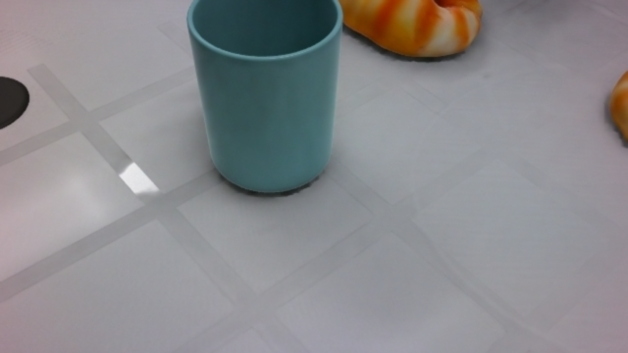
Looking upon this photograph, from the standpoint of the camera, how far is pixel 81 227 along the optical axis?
0.36m

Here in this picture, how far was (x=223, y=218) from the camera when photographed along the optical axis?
36.5 centimetres

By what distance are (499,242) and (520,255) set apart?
12 mm

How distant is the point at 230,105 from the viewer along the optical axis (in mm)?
328

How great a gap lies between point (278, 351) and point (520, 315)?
0.12 m

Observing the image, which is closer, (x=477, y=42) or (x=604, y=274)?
(x=604, y=274)

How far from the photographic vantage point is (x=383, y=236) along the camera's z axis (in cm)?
35.8

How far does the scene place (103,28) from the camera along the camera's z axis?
0.49m

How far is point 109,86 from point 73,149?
60mm

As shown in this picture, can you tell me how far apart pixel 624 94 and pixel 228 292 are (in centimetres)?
27.0

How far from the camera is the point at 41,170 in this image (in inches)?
15.29

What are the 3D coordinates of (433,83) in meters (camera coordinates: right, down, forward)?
(0.080, -0.062, 0.448)

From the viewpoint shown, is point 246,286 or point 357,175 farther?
point 357,175

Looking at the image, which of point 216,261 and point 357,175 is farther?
point 357,175

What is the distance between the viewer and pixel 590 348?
0.31 m

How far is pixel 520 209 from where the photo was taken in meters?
0.37

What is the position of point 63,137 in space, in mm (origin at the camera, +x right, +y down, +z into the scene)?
(-153, -24, 407)
